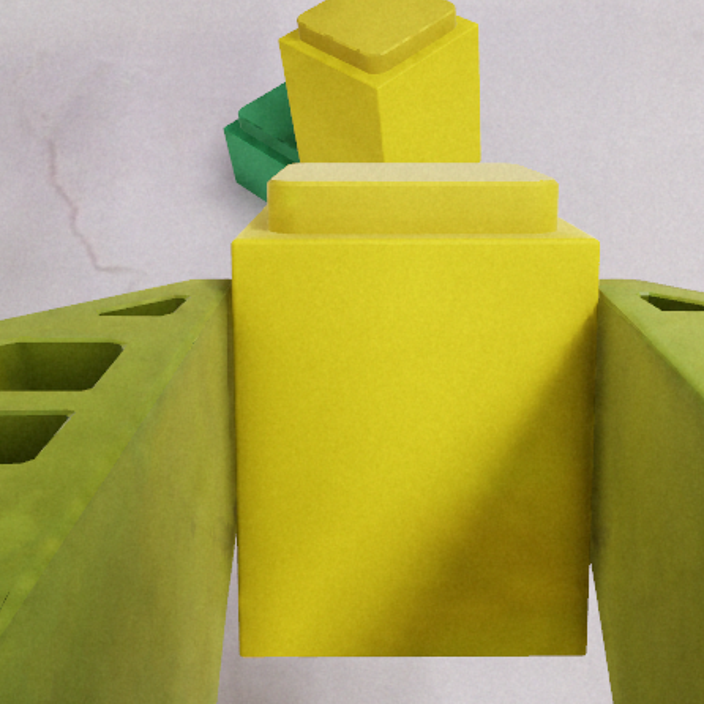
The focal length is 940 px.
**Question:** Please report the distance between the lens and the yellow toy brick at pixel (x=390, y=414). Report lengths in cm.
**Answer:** Depth: 8.4 centimeters.

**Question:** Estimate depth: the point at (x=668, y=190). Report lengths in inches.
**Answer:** Depth: 9.6 inches.

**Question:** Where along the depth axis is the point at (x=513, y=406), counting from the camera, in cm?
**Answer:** It's 8.4 centimeters away.

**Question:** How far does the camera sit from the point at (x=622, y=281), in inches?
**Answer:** 3.4 inches.

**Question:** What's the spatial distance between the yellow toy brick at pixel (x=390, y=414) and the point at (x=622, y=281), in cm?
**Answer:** Close to 2.4 centimeters.

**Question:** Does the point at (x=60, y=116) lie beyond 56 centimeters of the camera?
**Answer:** no

